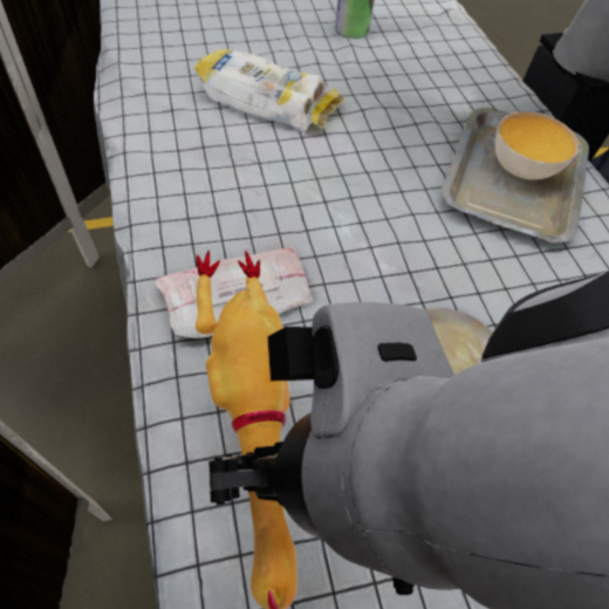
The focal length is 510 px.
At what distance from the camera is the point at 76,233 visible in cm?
137.9

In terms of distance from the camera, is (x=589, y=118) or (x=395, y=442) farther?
(x=589, y=118)

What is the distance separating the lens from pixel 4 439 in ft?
2.18

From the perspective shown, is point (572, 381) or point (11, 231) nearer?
point (572, 381)

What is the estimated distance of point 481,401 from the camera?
15.7 cm

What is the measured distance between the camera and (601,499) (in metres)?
0.12

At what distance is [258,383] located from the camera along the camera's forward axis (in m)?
0.40

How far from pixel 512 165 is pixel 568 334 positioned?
0.61 metres

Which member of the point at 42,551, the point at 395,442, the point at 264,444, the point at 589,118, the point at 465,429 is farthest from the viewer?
the point at 589,118

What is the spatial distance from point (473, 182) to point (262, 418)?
0.52 meters

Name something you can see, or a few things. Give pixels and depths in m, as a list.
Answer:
- orange rubber chicken (239,385): 0.397 m
- bowl (503,150): 0.719 m

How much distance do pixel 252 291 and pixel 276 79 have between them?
0.45m

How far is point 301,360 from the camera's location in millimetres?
260

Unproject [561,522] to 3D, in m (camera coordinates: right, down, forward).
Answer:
(0.062, 0.053, 0.123)

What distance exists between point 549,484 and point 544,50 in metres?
1.07

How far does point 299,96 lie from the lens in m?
0.76

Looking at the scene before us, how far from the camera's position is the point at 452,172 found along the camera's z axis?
729mm

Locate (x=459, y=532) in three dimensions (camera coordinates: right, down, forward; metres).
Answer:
(0.046, 0.068, 0.150)
